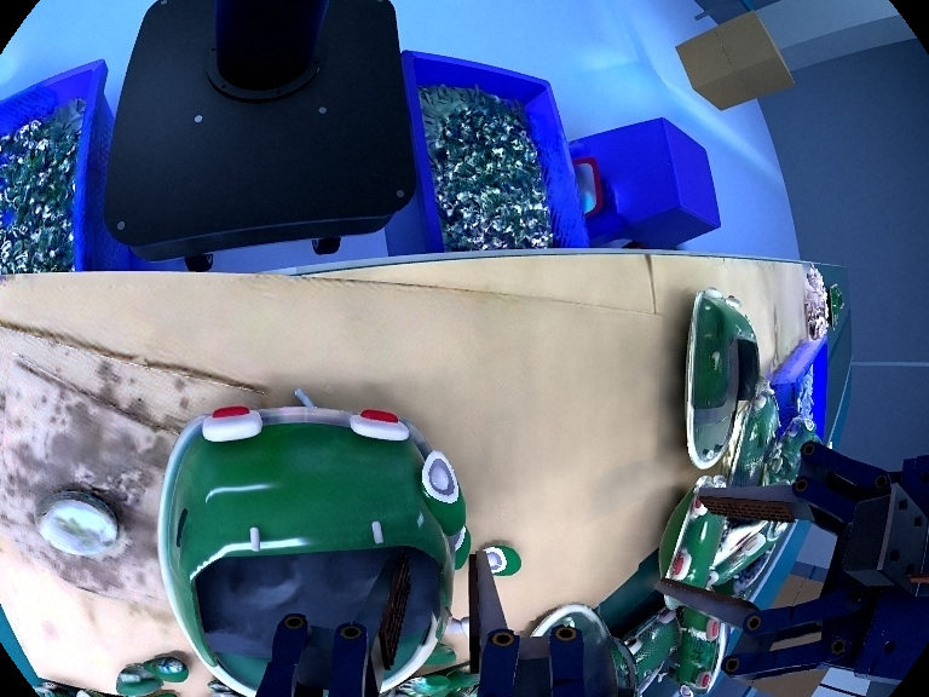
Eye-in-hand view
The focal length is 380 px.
Lining the jaws up with the green housing @ column 708, row 405 requires a translation of 22.4 cm to the right and 4.7 cm up.
Compared with the jaws, the spot at pixel column 299, row 389 is off to the left.
The displacement from the fingertips to the spot at pixel column 286, row 374 in the end-effector frame is 7.4 cm to the left, 8.5 cm up and 2.3 cm forward.
Measured from the fingertips in the gripper frame, the spot at pixel column 404, row 298 lies 2.0 cm to the left, 12.4 cm up and 5.2 cm forward.
